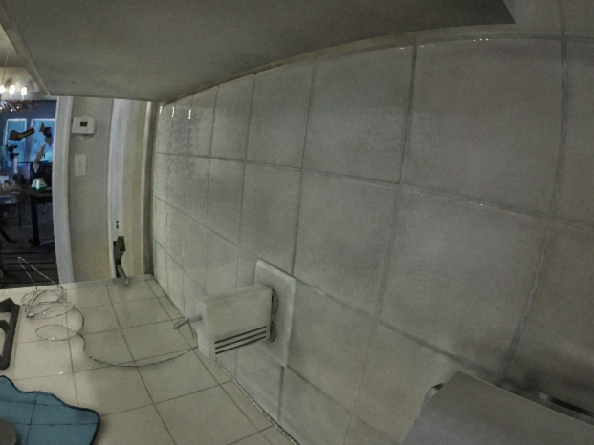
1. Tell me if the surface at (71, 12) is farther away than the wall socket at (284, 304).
No.
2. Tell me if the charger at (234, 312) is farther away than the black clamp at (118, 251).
No.
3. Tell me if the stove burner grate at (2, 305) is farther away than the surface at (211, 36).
Yes.
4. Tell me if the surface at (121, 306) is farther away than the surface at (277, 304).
Yes.
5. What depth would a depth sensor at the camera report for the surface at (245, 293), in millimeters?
318 mm.
